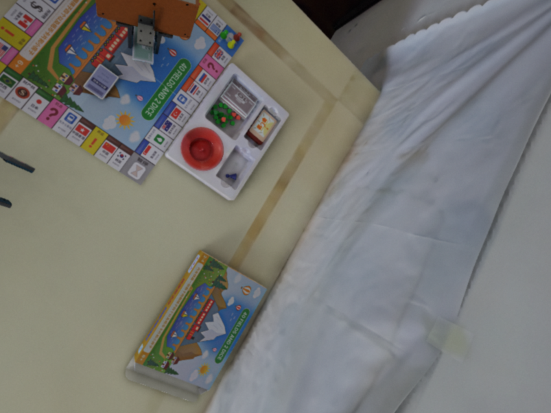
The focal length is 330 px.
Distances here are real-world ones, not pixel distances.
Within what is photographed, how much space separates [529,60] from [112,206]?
0.896m

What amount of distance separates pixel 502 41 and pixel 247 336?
3.043ft

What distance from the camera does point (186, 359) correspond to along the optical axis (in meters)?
0.777

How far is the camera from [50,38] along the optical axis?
64.2cm

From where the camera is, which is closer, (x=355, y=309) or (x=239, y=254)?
(x=355, y=309)

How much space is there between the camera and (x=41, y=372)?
682 mm

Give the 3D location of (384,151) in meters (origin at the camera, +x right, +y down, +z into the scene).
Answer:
(0.278, -0.140, 0.846)

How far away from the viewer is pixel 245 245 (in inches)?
33.99

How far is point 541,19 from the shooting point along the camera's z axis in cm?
68.2

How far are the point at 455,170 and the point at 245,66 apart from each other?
0.541 m

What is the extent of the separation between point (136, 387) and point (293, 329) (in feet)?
1.310

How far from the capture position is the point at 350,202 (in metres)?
0.846

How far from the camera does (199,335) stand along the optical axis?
0.787 meters

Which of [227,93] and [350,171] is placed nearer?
[227,93]

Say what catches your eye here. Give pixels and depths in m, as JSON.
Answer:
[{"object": "white plastic tray", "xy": [237, 157], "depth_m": 0.832}, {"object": "red round plastic dish", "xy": [197, 153], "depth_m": 0.773}, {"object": "colourful game box", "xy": [219, 311], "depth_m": 0.804}]

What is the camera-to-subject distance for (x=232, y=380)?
827 mm

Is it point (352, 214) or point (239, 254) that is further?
point (239, 254)

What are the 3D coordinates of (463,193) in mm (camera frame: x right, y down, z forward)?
(335, -24, 596)
